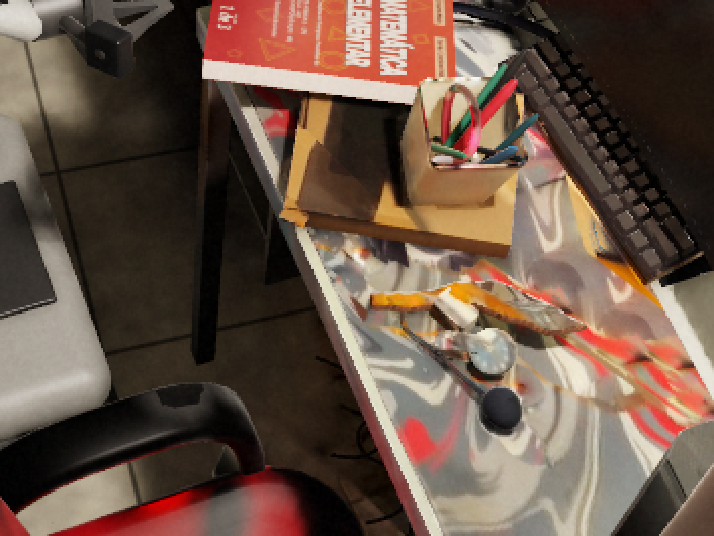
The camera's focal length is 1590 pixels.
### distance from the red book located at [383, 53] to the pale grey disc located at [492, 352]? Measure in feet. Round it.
Approx. 1 foot

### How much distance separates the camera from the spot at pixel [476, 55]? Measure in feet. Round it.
Approx. 5 feet

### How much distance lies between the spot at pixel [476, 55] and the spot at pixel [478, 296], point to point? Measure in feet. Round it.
Approx. 1 foot

